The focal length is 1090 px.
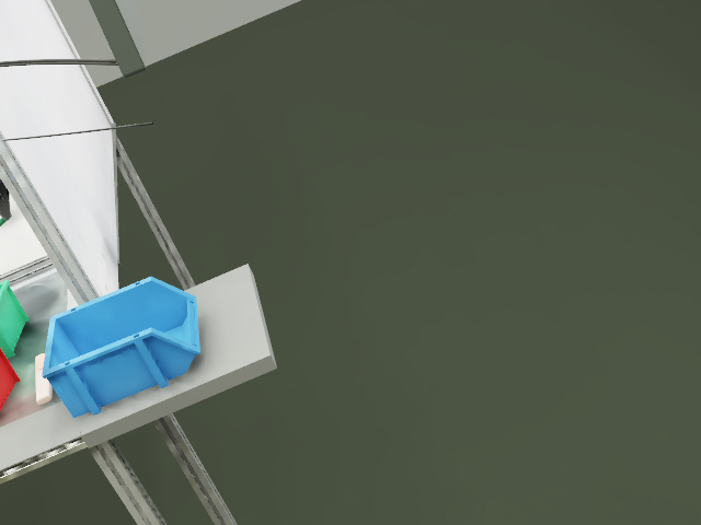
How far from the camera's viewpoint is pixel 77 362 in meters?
1.483

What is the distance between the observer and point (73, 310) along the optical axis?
1615 millimetres

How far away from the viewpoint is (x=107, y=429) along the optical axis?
150.4cm

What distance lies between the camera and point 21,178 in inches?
63.87

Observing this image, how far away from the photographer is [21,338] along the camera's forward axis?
1.794m

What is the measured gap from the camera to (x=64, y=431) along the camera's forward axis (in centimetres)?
152.4

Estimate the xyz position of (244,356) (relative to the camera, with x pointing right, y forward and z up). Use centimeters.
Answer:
(-14.7, 152.0, -13.0)

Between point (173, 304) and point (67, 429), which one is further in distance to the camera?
point (173, 304)

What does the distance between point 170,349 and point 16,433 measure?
10.40 inches

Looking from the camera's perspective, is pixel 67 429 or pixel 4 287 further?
pixel 4 287

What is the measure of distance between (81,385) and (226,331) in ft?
0.716

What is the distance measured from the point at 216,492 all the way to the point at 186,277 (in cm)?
101.3

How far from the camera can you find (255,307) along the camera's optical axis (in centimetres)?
161.5

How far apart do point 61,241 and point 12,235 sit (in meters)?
0.535

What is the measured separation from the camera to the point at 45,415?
1576 mm

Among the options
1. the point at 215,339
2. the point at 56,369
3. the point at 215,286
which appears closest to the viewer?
the point at 56,369

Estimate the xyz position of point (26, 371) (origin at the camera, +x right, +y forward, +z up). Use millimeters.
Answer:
(-502, 1699, -169)
